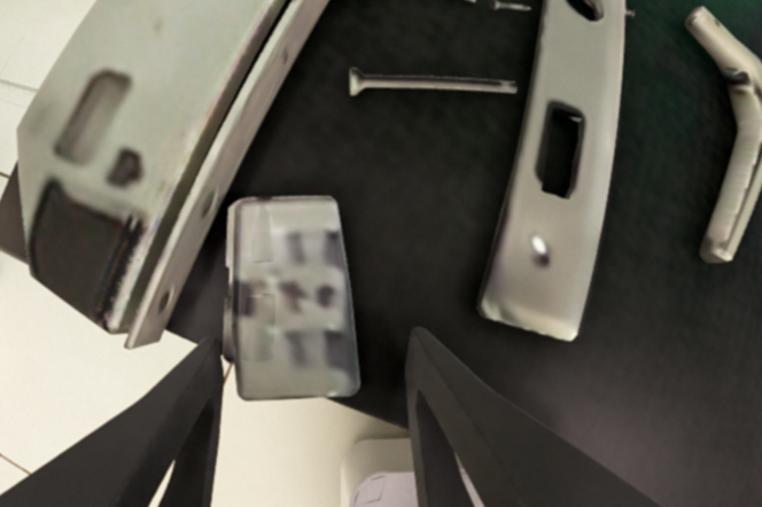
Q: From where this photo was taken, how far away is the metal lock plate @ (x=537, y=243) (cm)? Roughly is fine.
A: 12 centimetres
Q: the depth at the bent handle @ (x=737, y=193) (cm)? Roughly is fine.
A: 11 centimetres
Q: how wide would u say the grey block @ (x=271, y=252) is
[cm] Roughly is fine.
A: 3 centimetres
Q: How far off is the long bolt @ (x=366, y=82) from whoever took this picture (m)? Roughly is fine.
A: 0.12 metres
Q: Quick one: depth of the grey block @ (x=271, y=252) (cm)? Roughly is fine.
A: 11 centimetres
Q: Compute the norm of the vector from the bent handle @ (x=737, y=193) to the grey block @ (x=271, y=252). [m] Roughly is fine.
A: 0.15 metres
